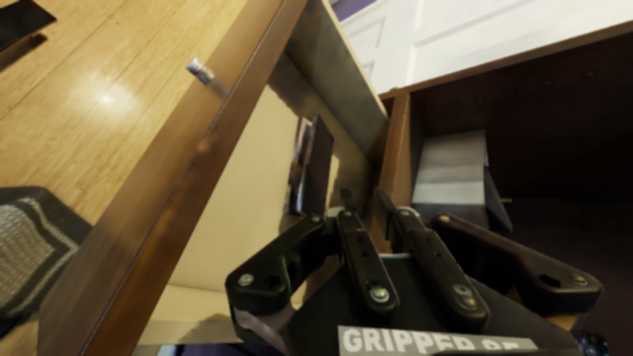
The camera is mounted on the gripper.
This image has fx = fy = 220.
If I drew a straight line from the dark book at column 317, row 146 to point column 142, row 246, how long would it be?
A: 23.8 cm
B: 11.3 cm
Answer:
A
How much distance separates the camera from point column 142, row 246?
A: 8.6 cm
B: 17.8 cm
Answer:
A
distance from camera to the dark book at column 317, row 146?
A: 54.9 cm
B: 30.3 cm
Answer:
B
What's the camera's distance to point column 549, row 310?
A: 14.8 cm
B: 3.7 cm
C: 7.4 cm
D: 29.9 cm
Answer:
C
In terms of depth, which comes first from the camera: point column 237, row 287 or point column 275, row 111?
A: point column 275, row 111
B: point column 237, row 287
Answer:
B
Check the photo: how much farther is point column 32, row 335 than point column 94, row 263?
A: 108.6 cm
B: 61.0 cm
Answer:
B
